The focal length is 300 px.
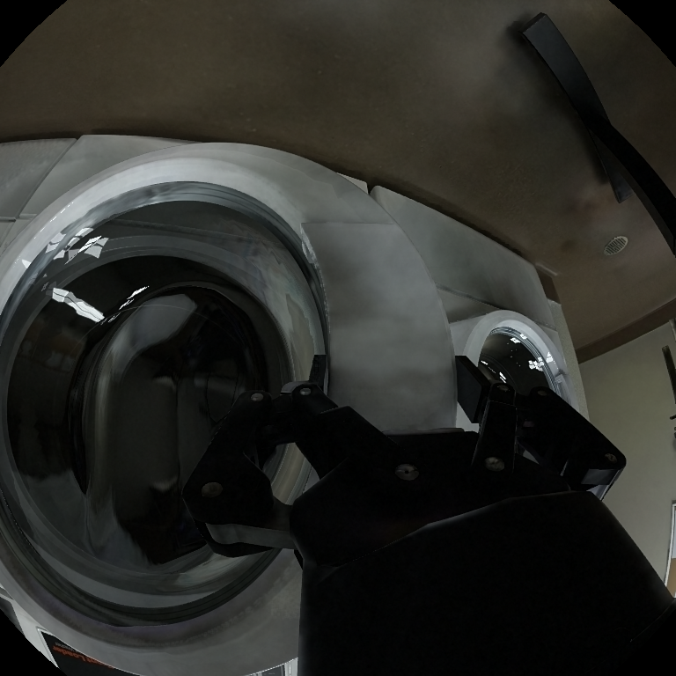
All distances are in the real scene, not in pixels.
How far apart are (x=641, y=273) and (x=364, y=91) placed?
5.151 feet

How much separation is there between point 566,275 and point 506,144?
79.1cm

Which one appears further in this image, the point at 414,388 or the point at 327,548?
the point at 414,388

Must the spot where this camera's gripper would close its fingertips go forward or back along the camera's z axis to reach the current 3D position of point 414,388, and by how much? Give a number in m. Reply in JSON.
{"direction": "back", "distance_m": 0.023}

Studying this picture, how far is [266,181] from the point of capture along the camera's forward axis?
21.7 cm

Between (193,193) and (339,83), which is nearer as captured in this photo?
(193,193)

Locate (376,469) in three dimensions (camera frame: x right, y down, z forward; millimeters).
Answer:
(10, 33, 70)

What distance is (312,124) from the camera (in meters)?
0.524

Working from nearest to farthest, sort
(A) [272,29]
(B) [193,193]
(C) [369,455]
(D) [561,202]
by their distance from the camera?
(C) [369,455] → (B) [193,193] → (A) [272,29] → (D) [561,202]

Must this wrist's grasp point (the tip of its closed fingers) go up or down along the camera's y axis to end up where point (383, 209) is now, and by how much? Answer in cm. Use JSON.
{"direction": "up", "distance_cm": 10.7}

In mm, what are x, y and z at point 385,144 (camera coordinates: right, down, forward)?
(107, -439, 575)

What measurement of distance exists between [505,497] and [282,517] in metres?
0.059

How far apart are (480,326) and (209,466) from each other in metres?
0.547

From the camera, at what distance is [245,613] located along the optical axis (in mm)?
103

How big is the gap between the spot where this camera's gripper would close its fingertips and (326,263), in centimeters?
6.9

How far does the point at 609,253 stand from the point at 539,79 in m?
0.875

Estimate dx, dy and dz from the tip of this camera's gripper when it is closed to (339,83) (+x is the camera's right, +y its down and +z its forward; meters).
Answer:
(-0.027, -0.513, 0.265)

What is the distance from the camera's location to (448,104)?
1.517 feet

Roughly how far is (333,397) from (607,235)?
1.265 m

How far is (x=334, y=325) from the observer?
15.4cm

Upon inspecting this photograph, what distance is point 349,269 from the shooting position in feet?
0.560

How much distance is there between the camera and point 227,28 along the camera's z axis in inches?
11.70

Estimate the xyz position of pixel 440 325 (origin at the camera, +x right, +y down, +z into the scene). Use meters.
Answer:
(0.058, -0.007, 0.161)

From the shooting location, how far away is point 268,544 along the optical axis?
0.215 feet

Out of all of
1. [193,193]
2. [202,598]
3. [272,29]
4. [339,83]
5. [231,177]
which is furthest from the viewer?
[339,83]

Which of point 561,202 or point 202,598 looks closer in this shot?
point 202,598

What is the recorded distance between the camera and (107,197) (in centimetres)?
24.3
